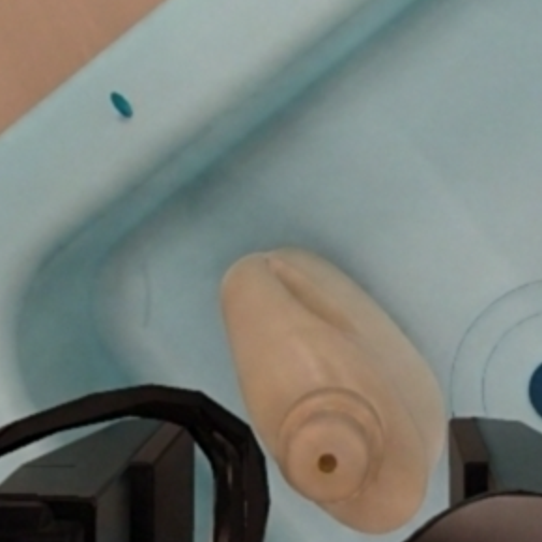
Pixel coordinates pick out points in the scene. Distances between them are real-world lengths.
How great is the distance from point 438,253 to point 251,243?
49 millimetres

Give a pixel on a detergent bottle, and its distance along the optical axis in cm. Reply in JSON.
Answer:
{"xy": [292, 359], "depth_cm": 18.2}

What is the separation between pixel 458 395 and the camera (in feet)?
0.85

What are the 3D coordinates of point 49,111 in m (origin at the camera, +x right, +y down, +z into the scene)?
(-0.044, -0.032, 0.199)

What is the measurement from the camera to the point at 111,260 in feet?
0.84

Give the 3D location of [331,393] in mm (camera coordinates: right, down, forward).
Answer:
(11, 21, 173)

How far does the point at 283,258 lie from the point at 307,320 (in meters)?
0.04

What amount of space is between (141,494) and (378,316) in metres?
0.11

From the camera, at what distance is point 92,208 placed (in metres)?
0.20

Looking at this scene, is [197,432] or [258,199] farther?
[258,199]

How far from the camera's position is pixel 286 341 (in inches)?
7.26

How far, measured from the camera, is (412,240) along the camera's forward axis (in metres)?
0.25

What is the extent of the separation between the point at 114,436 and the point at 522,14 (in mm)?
157

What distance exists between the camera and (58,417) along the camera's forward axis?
0.07m

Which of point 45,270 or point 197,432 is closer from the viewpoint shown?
point 197,432

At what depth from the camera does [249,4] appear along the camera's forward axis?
0.19m

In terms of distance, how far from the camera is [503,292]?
25.3 cm
